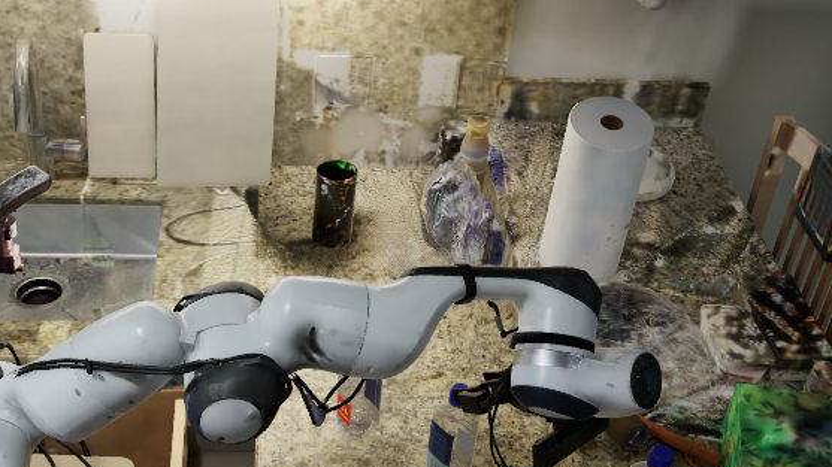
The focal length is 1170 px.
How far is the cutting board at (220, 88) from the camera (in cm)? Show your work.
Real span ≈ 23.6 cm
Opposite edges: (156, 88), (275, 88)
Span in the image = 275 - 156 = 119 px
Depth = focal length · real span / span in the image = 1170 · 23.6 / 119 = 232.0 cm
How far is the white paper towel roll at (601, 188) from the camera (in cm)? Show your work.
Real span ≈ 13.9 cm
Opposite edges: (555, 176), (636, 198)
Span in the image = √((636 - 555)² + (198 - 176)²) = 84 px
Depth = focal length · real span / span in the image = 1170 · 13.9 / 84 = 193.6 cm
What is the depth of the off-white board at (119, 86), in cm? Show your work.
Real span ≈ 30.7 cm
Opposite edges: (118, 33), (121, 177)
Span in the image = √((121 - 118)² + (177 - 33)²) = 144 px
Depth = focal length · real span / span in the image = 1170 · 30.7 / 144 = 249.4 cm
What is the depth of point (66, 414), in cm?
133.0
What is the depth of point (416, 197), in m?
2.449
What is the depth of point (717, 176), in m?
2.371
